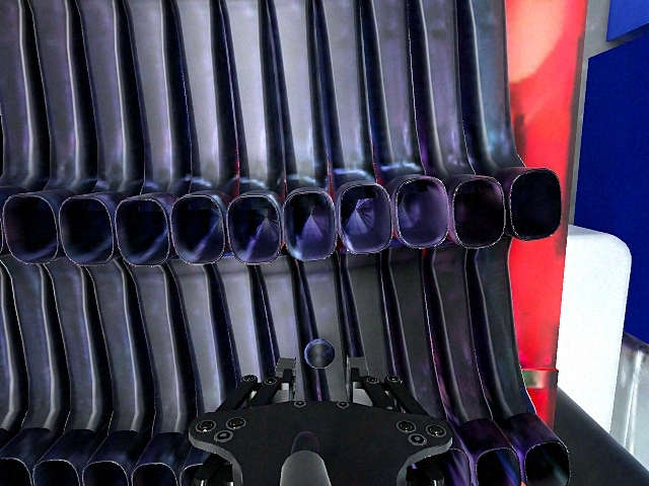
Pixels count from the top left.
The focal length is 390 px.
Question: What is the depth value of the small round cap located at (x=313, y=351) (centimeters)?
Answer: 22.0

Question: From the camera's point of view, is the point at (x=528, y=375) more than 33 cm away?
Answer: No.

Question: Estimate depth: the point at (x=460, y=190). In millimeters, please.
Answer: 190

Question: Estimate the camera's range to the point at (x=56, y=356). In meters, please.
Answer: 0.228

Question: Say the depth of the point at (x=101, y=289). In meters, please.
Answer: 0.219

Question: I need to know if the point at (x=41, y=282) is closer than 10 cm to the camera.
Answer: No.

